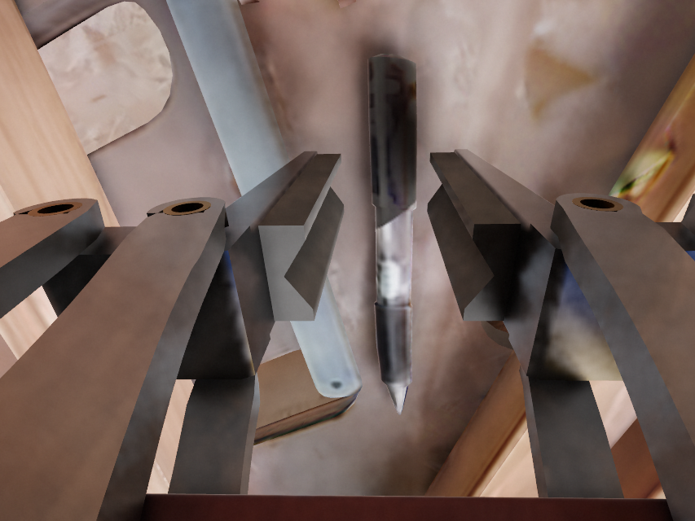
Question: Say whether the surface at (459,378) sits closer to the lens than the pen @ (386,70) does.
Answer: No.

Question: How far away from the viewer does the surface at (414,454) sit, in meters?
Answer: 0.182

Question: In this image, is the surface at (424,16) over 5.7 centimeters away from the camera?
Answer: Yes.

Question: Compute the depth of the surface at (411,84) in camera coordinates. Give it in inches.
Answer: 4.4

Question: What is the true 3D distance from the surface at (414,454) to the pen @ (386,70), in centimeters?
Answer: 17.3

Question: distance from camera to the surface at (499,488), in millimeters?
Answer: 145

